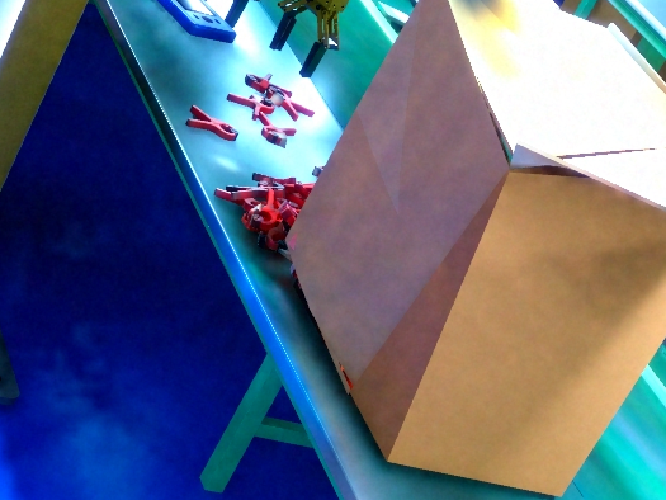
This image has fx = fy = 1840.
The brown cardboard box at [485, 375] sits eight feet from the camera.
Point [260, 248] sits nine feet from the camera.
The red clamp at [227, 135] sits ten feet from the camera.
